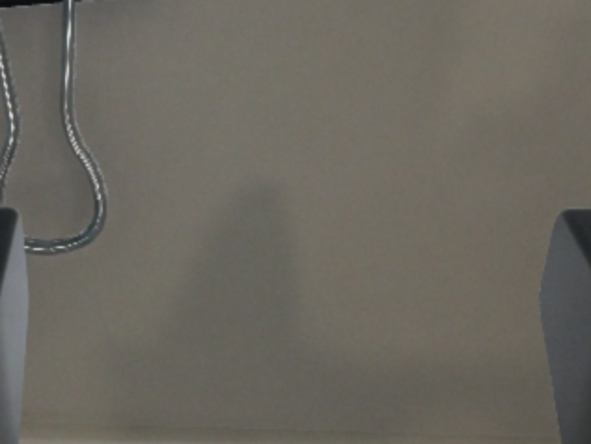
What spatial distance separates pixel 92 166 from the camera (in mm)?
155

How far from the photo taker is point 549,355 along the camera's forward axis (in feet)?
0.36

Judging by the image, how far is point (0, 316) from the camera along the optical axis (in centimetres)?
9.1

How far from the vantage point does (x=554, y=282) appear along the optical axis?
10.7 centimetres

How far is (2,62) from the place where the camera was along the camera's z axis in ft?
0.50

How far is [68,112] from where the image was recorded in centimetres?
15.3

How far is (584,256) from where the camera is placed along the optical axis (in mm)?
99

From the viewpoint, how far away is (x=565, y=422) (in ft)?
0.34
